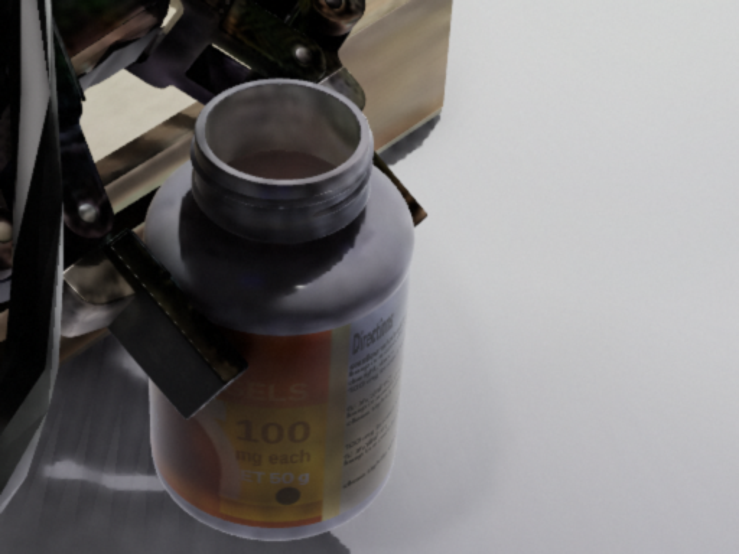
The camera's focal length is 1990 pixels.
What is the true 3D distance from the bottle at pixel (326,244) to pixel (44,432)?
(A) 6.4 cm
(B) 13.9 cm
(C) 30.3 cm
B

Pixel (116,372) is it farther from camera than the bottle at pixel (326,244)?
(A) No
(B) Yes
B

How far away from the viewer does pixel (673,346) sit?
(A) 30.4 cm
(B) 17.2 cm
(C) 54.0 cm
C

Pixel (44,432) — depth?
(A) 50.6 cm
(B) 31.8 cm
A

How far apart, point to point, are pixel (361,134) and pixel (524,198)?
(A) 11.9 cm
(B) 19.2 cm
B

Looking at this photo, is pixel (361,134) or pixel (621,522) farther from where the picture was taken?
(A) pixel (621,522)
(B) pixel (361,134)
A

